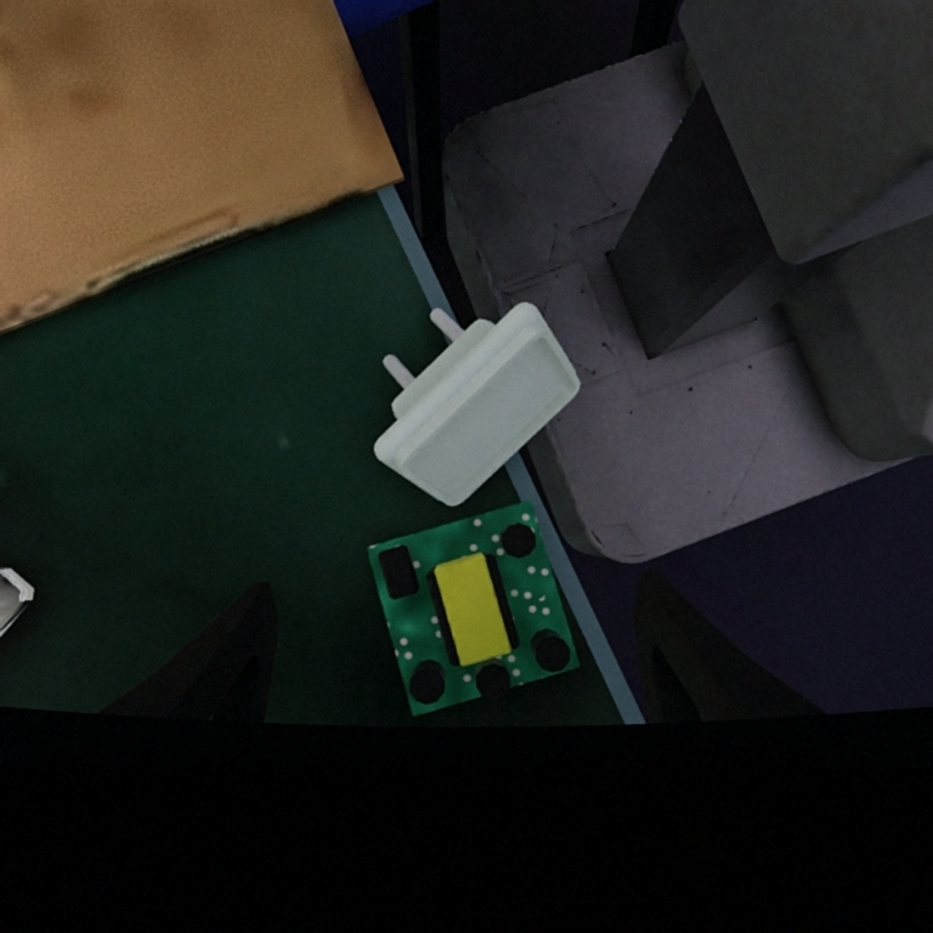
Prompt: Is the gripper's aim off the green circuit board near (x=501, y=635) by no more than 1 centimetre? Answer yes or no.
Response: No.

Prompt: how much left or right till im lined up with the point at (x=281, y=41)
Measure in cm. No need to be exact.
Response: 5 centimetres to the left.

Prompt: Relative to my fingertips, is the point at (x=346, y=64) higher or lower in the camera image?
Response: Higher.

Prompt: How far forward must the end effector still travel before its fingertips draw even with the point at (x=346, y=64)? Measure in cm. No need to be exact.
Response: 12 centimetres.

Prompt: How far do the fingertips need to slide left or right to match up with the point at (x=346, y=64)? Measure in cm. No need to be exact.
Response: 3 centimetres to the left.

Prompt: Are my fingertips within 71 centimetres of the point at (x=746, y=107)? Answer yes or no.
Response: Yes.

